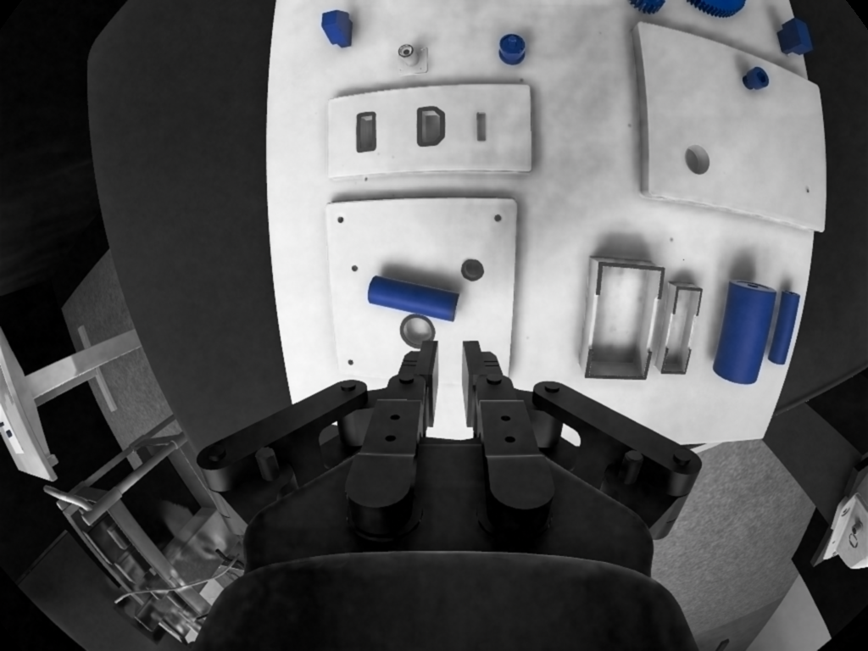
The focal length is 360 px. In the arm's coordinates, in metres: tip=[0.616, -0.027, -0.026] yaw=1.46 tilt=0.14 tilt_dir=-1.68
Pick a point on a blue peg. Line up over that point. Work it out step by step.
Blue peg: at (401, 292)
Going straight down, the gripper lands at: (463, 327)
Gap right in the image ≈ -0.032 m
Gap up in the image ≈ 0.023 m
Image right, in the arm's axes = (cos(yaw), sin(yaw)) = (cos(1.46), sin(1.46)) = (0.111, 0.994)
Image up, in the arm's axes = (-sin(yaw), cos(yaw)) = (-0.994, 0.111)
Move = gap right × image right + gap up × image up = -0.032 × (0.111, 0.994) + 0.023 × (-0.994, 0.111) = (-0.026, -0.029) m
New position = tip + move = (0.616, -0.027) + (-0.026, -0.029) = (0.590, -0.056) m
Length of the move = √((-0.026)² + (-0.029)²) = 0.039 m
Lined up before the move (within 0.02 m)? 0.039 ≥ 0.02, so no
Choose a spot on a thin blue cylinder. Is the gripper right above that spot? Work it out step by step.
Thin blue cylinder: at (781, 351)
Going straight down, the gripper lands at: (463, 327)
Gap right in the image ≈ 0.224 m
Gap up in the image ≈ -0.003 m
Image right, in the arm's axes = (cos(yaw), sin(yaw)) = (cos(1.46), sin(1.46)) = (0.111, 0.994)
Image up, in the arm's axes = (-sin(yaw), cos(yaw)) = (-0.994, 0.111)
Move = gap right × image right + gap up × image up = 0.224 × (0.111, 0.994) + (-0.003) × (-0.994, 0.111) = (0.028, 0.222) m
New position = tip + move = (0.616, -0.027) + (0.028, 0.222) = (0.644, 0.195) m
Length of the move = √(0.028² + 0.222²) = 0.224 m
Lined up (within 0.02 m)? 0.224 ≥ 0.02, so no
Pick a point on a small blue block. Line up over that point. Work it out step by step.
Small blue block: at (341, 28)
Going straight down, the gripper lands at: (463, 327)
Gap right in the image ≈ -0.068 m
Gap up in the image ≈ 0.180 m
Image right, in the arm's axes = (cos(yaw), sin(yaw)) = (cos(1.46), sin(1.46)) = (0.111, 0.994)
Image up, in the arm's axes = (-sin(yaw), cos(yaw)) = (-0.994, 0.111)
Move = gap right × image right + gap up × image up = -0.068 × (0.111, 0.994) + 0.180 × (-0.994, 0.111) = (-0.186, -0.048) m
New position = tip + move = (0.616, -0.027) + (-0.186, -0.048) = (0.430, -0.075) m
Length of the move = √((-0.186)² + (-0.048)²) = 0.192 m
Lined up before the move (within 0.02 m)? 0.192 ≥ 0.02, so no
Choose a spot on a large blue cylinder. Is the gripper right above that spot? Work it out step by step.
Large blue cylinder: at (759, 303)
Going straight down, the gripper lands at: (463, 327)
Gap right in the image ≈ 0.174 m
Gap up in the image ≈ 0.031 m
Image right, in the arm's axes = (cos(yaw), sin(yaw)) = (cos(1.46), sin(1.46)) = (0.111, 0.994)
Image up, in the arm's axes = (-sin(yaw), cos(yaw)) = (-0.994, 0.111)
Move = gap right × image right + gap up × image up = 0.174 × (0.111, 0.994) + 0.031 × (-0.994, 0.111) = (-0.012, 0.176) m
New position = tip + move = (0.616, -0.027) + (-0.012, 0.176) = (0.604, 0.149) m
Length of the move = √((-0.012)² + 0.176²) = 0.176 m
Lined up (within 0.02 m)? 0.176 ≥ 0.02, so no
